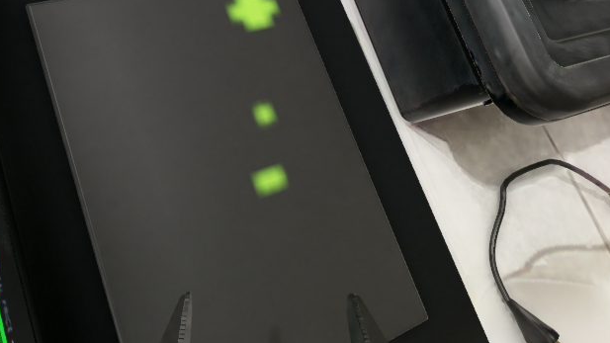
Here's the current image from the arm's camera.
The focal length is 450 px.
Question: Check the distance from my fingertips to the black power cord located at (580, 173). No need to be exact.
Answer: 0.42 m.

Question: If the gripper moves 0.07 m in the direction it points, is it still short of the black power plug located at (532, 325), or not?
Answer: Yes

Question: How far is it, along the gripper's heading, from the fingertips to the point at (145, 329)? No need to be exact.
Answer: The point at (145, 329) is 0.06 m ahead.

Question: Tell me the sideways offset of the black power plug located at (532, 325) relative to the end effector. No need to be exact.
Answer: About 0.22 m right.

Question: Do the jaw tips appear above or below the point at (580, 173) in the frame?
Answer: The jaw tips appear below the point at (580, 173) in the frame.

